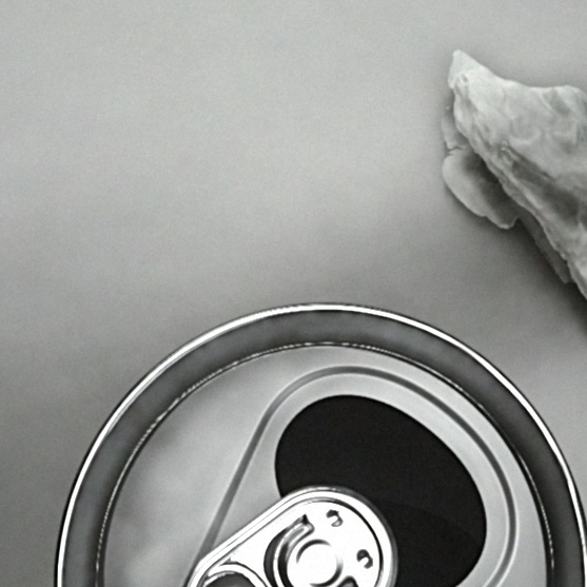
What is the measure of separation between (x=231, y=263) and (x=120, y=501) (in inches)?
6.44

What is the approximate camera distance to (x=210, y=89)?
29.2 centimetres

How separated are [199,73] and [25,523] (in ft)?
0.42

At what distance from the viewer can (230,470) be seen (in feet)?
0.37

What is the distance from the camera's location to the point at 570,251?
0.826ft

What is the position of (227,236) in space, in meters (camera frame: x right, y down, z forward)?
(-0.017, -0.015, 0.277)

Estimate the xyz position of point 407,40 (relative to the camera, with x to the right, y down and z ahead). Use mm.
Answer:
(32, -72, 293)

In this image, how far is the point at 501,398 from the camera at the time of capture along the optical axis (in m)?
0.11

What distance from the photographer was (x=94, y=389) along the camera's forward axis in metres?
0.27

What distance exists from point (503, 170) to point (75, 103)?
12.1 cm

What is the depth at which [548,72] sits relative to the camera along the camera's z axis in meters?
0.29

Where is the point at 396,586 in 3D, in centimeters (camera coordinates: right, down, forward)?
(1.1, 3.1, 11.1)

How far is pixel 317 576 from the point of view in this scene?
0.11m

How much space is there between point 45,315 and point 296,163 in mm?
77

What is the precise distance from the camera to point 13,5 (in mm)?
304

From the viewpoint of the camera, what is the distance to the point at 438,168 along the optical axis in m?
0.28

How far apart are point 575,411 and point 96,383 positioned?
0.391 ft
